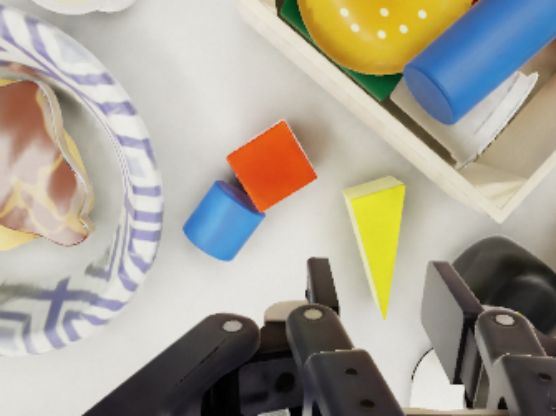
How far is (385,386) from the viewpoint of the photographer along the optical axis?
8.7 cm

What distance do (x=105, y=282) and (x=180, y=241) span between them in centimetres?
4.4

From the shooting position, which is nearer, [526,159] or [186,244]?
[526,159]

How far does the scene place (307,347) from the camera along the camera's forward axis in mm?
107

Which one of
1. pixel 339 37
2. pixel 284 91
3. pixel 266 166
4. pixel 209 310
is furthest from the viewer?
pixel 209 310

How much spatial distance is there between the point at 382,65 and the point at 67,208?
152 millimetres

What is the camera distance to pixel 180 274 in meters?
0.272

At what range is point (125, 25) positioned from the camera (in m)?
0.250

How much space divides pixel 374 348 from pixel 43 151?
18.9 centimetres

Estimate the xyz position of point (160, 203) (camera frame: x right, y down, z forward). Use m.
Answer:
(-0.050, -0.002, 0.228)

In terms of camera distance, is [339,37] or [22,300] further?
[22,300]

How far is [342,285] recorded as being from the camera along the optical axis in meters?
0.272

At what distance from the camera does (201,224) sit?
0.239 metres

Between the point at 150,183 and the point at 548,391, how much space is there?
0.174 metres

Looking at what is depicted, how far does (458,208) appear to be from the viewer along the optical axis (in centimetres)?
26.3

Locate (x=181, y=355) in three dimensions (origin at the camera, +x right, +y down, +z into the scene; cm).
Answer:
(-1.9, 2.9, 10.3)

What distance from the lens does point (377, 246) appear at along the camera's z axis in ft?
0.773
